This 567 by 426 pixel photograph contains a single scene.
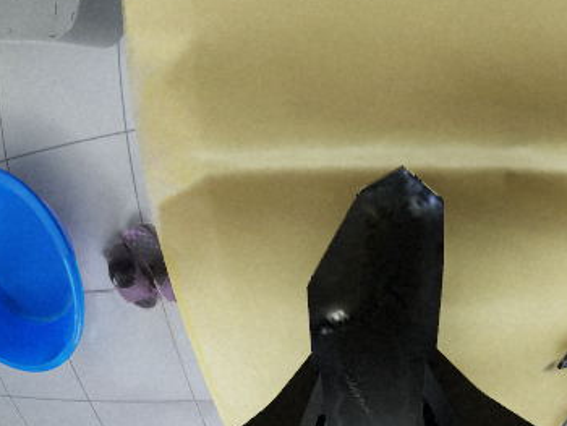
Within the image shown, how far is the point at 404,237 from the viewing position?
75 millimetres

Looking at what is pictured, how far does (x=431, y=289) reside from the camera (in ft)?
0.250

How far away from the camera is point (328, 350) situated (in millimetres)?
87

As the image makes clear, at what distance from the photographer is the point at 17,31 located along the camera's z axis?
20.67 inches

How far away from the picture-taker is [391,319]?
0.270 ft

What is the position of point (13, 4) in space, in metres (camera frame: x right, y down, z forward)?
(-0.459, -0.340, 0.511)

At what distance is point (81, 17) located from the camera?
53.3 cm

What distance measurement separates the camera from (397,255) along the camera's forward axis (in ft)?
0.251

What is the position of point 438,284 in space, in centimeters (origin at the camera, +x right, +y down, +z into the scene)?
(3.0, 1.4, 7.5)

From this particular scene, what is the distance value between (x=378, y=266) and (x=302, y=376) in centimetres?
3.1

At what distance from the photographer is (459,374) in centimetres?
7.3

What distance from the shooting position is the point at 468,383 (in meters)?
0.068

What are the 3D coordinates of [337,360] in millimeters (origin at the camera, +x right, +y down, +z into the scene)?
(12, 34, 88)

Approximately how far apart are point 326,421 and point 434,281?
0.050 m
